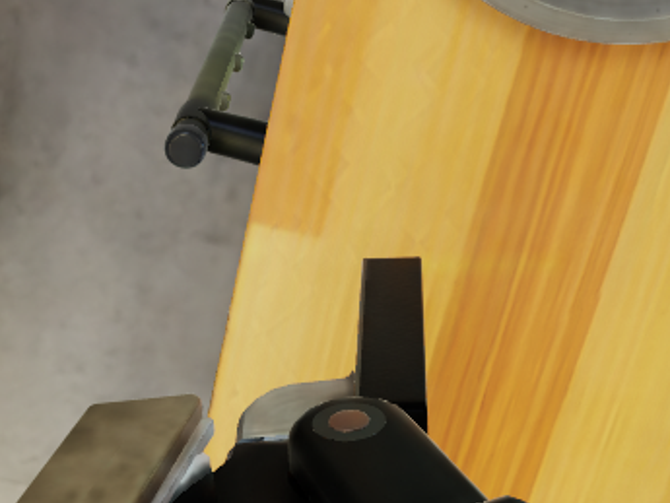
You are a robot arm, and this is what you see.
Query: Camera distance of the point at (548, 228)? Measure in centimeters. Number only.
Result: 28.5
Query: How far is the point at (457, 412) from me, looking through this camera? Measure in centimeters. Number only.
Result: 30.4
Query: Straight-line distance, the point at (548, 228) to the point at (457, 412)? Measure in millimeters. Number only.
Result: 49
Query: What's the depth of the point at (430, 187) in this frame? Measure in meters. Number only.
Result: 0.282
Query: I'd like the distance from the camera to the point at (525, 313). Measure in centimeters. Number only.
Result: 29.3
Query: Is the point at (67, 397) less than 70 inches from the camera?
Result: yes
